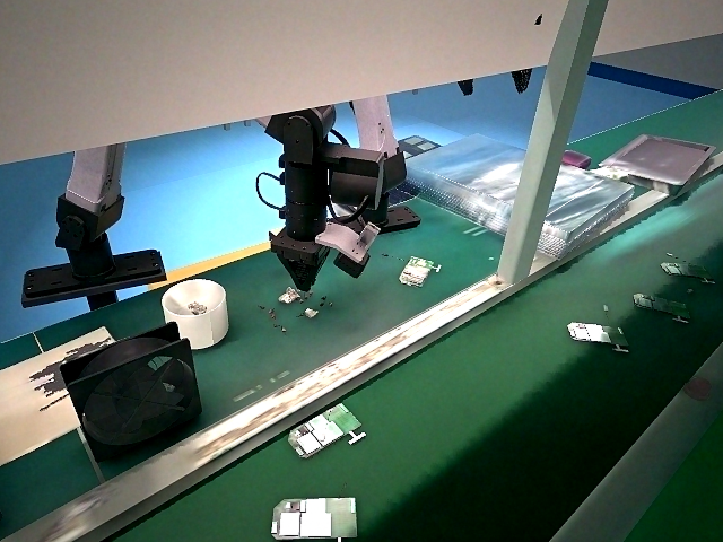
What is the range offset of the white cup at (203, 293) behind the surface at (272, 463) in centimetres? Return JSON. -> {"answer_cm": 15.3}
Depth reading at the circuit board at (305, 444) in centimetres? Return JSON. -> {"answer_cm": 61.7}
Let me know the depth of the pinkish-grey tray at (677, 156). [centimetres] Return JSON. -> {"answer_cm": 143.1}
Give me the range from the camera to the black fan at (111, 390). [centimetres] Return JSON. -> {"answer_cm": 55.3}
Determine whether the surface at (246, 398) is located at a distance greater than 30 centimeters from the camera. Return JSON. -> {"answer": true}
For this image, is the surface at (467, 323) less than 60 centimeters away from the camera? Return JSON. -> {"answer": false}
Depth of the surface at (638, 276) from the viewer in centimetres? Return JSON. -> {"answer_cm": 98.0}
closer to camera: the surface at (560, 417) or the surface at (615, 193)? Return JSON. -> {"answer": "surface at (560, 417)"}
